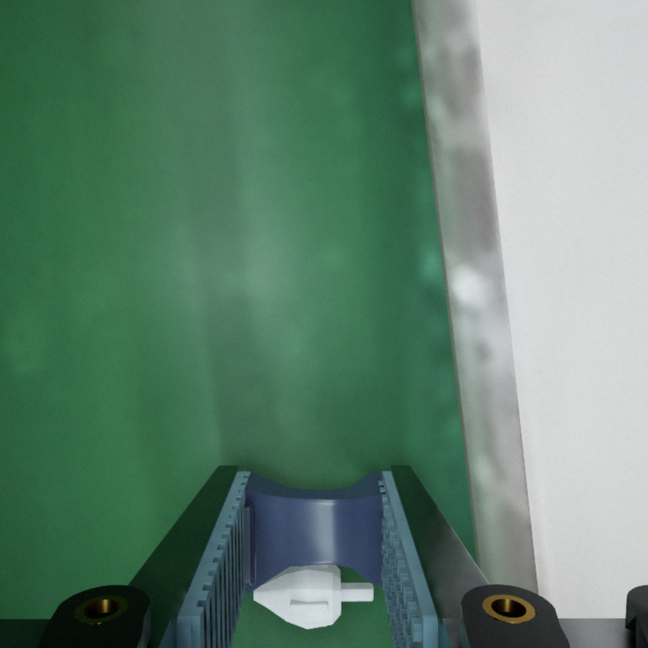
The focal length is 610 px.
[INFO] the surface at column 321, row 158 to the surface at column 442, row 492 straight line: 0.088 m.
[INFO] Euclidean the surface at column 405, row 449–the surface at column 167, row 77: 0.107 m.
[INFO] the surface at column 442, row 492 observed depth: 0.155 m.
